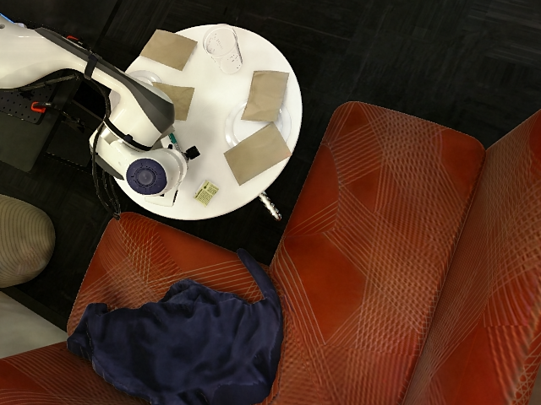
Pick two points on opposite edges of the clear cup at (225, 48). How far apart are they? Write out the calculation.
Actual span ~ 8.7 cm
Endpoints: (208, 54), (238, 44)
Apparent span = sqrt((238 - 208)**2 + (54 - 44)**2) = 32 px
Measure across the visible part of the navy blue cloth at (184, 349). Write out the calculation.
Actual span ~ 59.7 cm
Endpoints: (104, 379), (282, 314)
Apparent span = sqrt((282 - 104)**2 + (379 - 314)**2) = 189 px
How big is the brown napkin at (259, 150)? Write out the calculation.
Actual span ~ 16.6 cm
Endpoints: (230, 168), (283, 137)
Apparent span = sqrt((283 - 230)**2 + (168 - 137)**2) = 61 px
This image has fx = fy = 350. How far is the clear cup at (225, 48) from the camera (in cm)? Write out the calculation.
Depth = focal length * actual span / apparent span = 350 * 8.7 / 32 = 95.2 cm
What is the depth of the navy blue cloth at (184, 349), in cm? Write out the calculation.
Depth = focal length * actual span / apparent span = 350 * 59.7 / 189 = 110.6 cm
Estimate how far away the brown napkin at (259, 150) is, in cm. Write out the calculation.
Depth = focal length * actual span / apparent span = 350 * 16.6 / 61 = 95.2 cm
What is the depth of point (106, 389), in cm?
108.8
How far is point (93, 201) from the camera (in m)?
1.850
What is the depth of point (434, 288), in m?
1.073
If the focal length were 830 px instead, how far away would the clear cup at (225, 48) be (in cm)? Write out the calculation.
Depth = focal length * actual span / apparent span = 830 * 8.7 / 32 = 225.7 cm
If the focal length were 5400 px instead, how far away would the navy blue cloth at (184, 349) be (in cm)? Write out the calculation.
Depth = focal length * actual span / apparent span = 5400 * 59.7 / 189 = 1705.7 cm
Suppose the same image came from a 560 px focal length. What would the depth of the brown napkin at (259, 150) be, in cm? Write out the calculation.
Depth = focal length * actual span / apparent span = 560 * 16.6 / 61 = 152.4 cm
